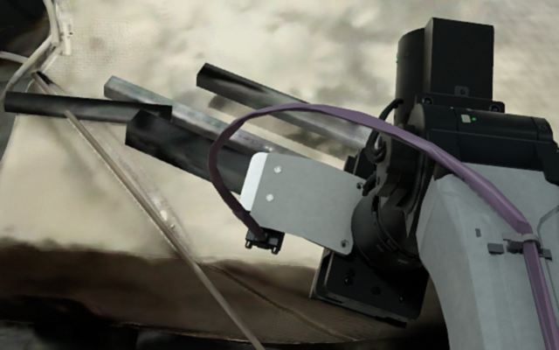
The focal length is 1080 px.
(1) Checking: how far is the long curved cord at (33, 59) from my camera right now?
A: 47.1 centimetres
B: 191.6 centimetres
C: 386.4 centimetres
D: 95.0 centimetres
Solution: D: 95.0 centimetres
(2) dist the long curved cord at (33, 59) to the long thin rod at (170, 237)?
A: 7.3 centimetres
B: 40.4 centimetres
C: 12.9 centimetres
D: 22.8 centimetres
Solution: D: 22.8 centimetres
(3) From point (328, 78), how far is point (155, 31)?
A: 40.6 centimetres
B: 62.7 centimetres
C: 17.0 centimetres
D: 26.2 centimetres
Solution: C: 17.0 centimetres
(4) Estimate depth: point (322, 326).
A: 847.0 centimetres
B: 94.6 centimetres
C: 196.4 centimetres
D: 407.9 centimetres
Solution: B: 94.6 centimetres
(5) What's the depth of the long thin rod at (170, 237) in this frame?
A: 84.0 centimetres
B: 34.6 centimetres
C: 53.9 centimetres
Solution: A: 84.0 centimetres
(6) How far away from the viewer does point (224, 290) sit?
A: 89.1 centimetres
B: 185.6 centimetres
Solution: A: 89.1 centimetres
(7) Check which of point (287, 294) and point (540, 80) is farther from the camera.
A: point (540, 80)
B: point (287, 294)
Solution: A: point (540, 80)
